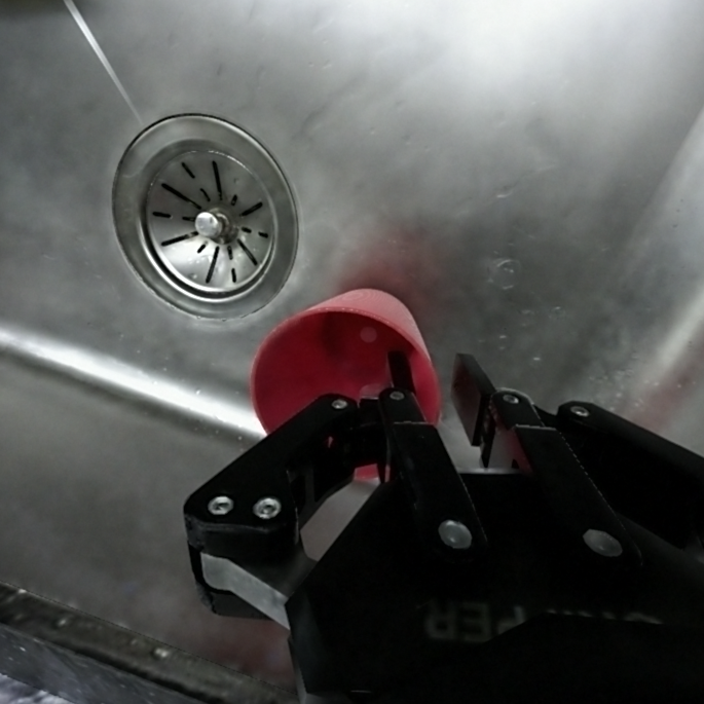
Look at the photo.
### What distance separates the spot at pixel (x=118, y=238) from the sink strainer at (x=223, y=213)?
I get 6.6 cm.

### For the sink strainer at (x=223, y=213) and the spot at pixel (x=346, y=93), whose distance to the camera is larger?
The sink strainer at (x=223, y=213) is deeper.

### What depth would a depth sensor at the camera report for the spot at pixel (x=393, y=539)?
Close to 7.8 cm.

